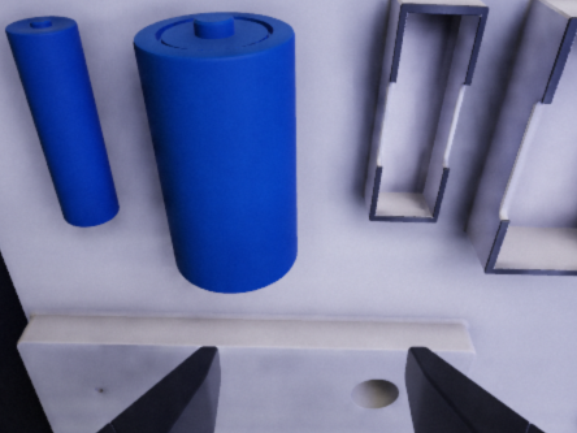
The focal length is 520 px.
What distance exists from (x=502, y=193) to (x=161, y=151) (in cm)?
8.3

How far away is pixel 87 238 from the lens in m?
0.160

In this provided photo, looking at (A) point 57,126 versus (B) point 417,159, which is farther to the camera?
(B) point 417,159

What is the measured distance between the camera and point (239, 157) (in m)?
0.107

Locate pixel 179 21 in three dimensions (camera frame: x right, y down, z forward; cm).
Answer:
(-2.3, -4.2, 11.6)

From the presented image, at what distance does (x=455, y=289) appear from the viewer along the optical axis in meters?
0.170

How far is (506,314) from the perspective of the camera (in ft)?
0.580

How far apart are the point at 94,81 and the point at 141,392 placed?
10.6 cm

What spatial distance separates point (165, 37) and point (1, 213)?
84 millimetres

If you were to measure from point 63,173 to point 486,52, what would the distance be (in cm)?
10.7

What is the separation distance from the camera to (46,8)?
123mm

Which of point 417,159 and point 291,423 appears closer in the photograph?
point 417,159

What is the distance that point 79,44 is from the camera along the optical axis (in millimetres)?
120

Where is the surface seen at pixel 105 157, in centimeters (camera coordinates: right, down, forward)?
(-4.7, -1.5, 13.5)

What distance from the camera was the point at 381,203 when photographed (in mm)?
144

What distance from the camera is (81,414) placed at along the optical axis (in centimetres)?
18.8

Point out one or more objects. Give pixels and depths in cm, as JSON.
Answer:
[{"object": "blue thick cylinder", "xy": [234, 64], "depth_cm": 9.7}, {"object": "blue thin rod", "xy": [69, 147], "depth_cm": 12.6}]

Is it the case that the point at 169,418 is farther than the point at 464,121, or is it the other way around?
the point at 464,121
